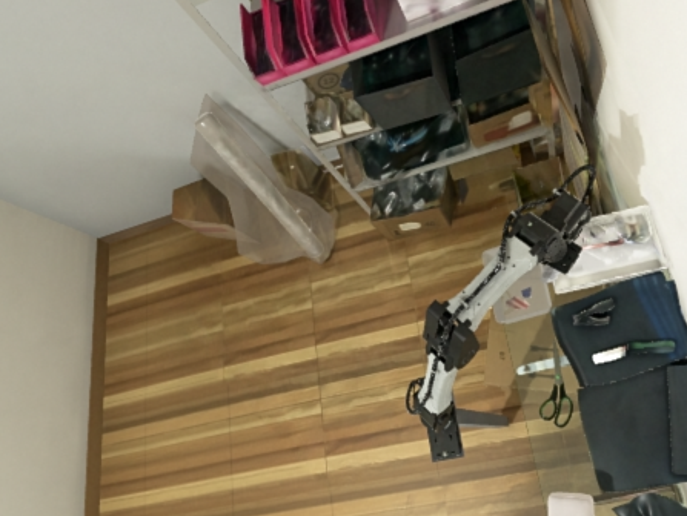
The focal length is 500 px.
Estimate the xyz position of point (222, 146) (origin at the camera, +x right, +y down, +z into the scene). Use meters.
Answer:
(-0.483, -0.452, 2.221)

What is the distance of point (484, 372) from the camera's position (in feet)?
6.56

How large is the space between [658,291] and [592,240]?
0.655 ft

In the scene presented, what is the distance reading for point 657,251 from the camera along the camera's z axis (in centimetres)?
107.6

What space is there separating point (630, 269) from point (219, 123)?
1705 mm

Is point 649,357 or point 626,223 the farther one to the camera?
point 626,223

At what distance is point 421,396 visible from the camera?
105.6 cm

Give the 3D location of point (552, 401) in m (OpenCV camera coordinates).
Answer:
(0.483, 0.334, 1.079)

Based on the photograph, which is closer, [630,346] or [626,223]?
[630,346]

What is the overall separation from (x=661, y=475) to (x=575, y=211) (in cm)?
59.8

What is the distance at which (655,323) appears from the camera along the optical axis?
101.9 cm

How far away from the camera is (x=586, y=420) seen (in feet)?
3.37

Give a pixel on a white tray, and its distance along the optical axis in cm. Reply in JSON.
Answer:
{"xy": [650, 255], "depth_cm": 108.3}

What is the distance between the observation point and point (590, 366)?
3.455 feet

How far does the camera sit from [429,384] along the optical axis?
97.8cm

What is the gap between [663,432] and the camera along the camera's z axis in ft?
3.14

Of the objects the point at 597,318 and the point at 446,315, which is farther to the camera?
the point at 597,318

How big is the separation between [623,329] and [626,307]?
0.168ft
